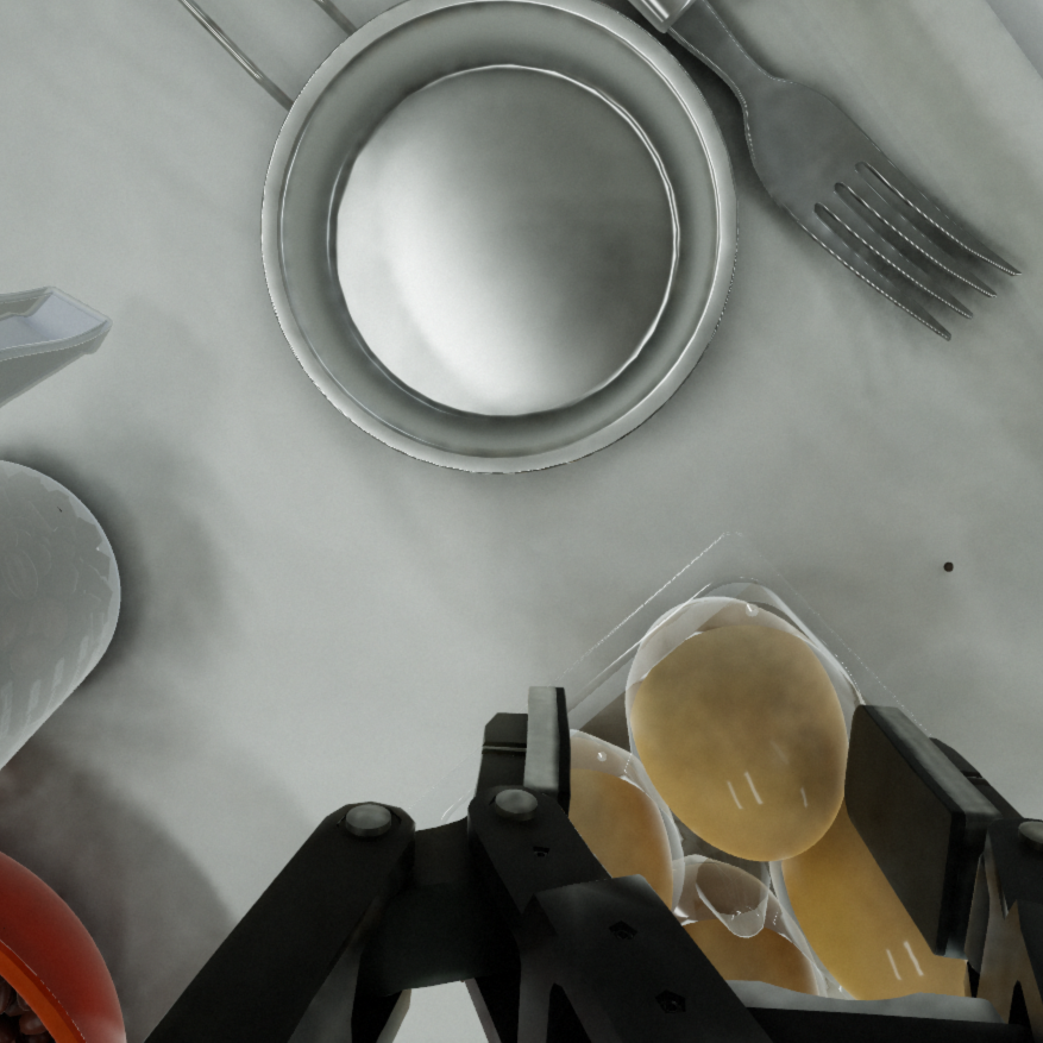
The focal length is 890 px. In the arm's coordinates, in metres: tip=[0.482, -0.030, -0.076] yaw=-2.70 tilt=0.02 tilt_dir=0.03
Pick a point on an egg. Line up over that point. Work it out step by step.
Egg: at (726, 693)
Spot straight below the gripper: (692, 717)
Gap right in the image ≈ 0.006 m
Gap up in the image ≈ 0.005 m
Image right, in the arm's axes = (cos(yaw), sin(yaw)) = (cos(-2.70), sin(-2.70)) = (-0.904, -0.427)
Image up, in the arm's axes = (-sin(yaw), cos(yaw)) = (0.427, -0.904)
Move = gap right × image right + gap up × image up = 0.006 × (-0.904, -0.427) + 0.005 × (0.427, -0.904) = (-0.003, -0.007) m
Goal = tip + move = (0.482, -0.030) + (-0.003, -0.007) = (0.479, -0.037) m
Length of the move = √((-0.003)² + (-0.007)²) = 0.008 m
Lined up to begin with (within 0.02 m)? 0.008 < 0.02, so yes
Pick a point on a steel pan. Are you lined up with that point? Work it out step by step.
Steel pan: at (462, 300)
Spot straight below the gripper: (692, 717)
Gap right in the image ≈ -0.053 m
Gap up in the image ≈ 0.078 m
Image right, in the arm's axes = (cos(yaw), sin(yaw)) = (cos(-2.70), sin(-2.70)) = (-0.904, -0.427)
Image up, in the arm's axes = (-sin(yaw), cos(yaw)) = (0.427, -0.904)
Move = gap right × image right + gap up × image up = -0.053 × (-0.904, -0.427) + 0.078 × (0.427, -0.904) = (0.081, -0.048) m
Goal = tip + move = (0.482, -0.030) + (0.081, -0.048) = (0.563, -0.078) m
Length of the move = √(0.081² + (-0.048)²) = 0.094 m
Lined up (within 0.02 m)? 0.094 ≥ 0.02, so no
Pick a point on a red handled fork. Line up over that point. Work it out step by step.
Red handled fork: at (806, 156)
Spot straight below the gripper: (692, 717)
Gap right in the image ≈ 0.025 m
Gap up in the image ≈ 0.114 m
Image right, in the arm's axes = (cos(yaw), sin(yaw)) = (cos(-2.70), sin(-2.70)) = (-0.904, -0.427)
Image up, in the arm's axes = (-sin(yaw), cos(yaw)) = (0.427, -0.904)
Move = gap right × image right + gap up × image up = 0.025 × (-0.904, -0.427) + 0.114 × (0.427, -0.904) = (0.026, -0.114) m
Goal = tip + move = (0.482, -0.030) + (0.026, -0.114) = (0.508, -0.144) m
Length of the move = √(0.026² + (-0.114)²) = 0.117 m
Lined up to begin with (within 0.02 m)? 0.117 ≥ 0.02, so no
